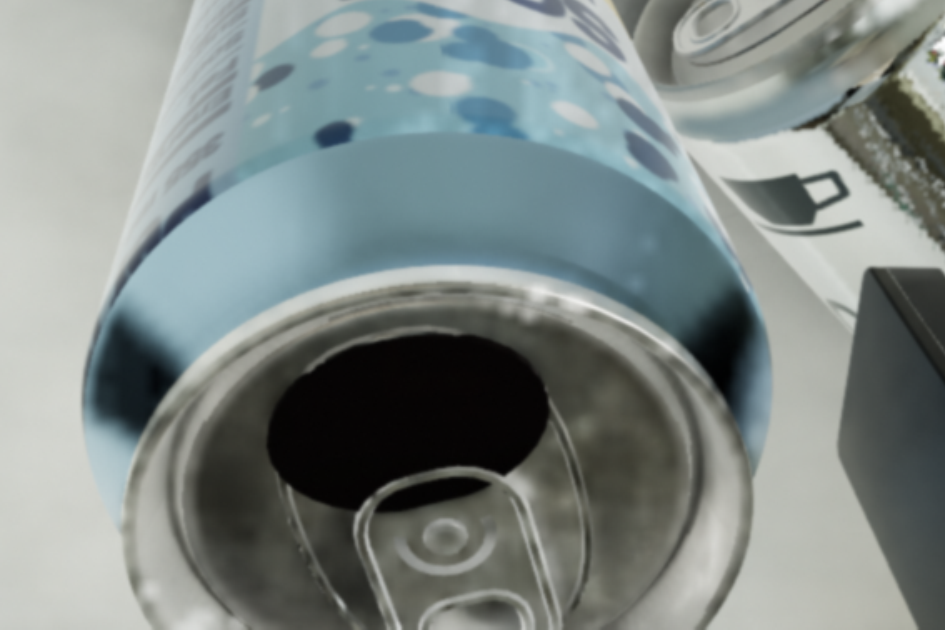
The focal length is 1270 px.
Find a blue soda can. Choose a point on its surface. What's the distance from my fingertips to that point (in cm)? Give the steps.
Where the fingertips would meet: at (412, 305), depth: about 13.3 cm
Blue soda can: at (367, 184), depth: about 10.3 cm
Ahead = object depth - fingertip depth = 10.3 - 13.3 = -3.0 cm
Right of the fingertips: about -0.3 cm
Down from the fingertips: about -1.2 cm
Total distance = sqrt(ahead^2 + right^2 + down^2) = sqrt((-3.0)^2 + (-0.3)^2 + (-1.2)^2) = 3.2 cm
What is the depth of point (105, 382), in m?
0.11
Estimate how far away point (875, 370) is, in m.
0.11
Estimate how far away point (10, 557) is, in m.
0.27
